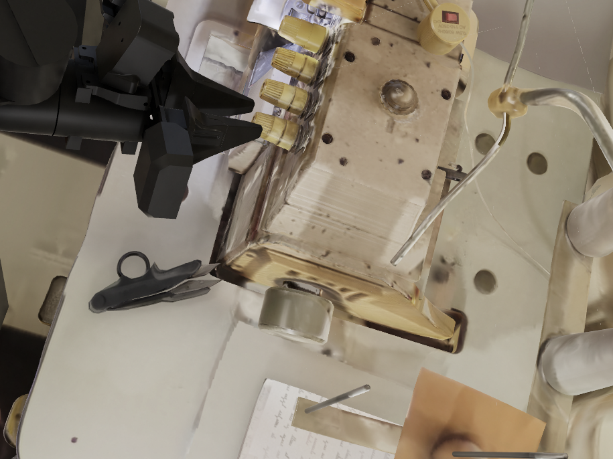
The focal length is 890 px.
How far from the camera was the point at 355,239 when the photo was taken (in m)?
0.741

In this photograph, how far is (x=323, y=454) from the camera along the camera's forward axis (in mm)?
825

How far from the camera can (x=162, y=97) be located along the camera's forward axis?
0.701 metres

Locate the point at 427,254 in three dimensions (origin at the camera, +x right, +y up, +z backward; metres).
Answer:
(0.110, -0.023, -0.813)

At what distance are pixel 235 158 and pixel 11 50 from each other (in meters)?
0.330

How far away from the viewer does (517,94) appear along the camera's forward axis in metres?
0.543

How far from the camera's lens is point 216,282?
843 millimetres

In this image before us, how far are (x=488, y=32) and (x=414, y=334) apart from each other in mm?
360

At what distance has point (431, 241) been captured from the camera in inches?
32.16

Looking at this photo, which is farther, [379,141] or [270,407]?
[270,407]

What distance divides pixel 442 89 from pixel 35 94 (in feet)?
1.078

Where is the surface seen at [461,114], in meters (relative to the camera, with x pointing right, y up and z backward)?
(0.150, 0.111, -0.855)

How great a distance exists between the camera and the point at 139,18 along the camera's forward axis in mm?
602

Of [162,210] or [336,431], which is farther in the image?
[336,431]

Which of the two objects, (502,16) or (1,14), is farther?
(502,16)

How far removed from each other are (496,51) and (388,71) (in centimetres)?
32.8

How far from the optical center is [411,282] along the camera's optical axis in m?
0.781
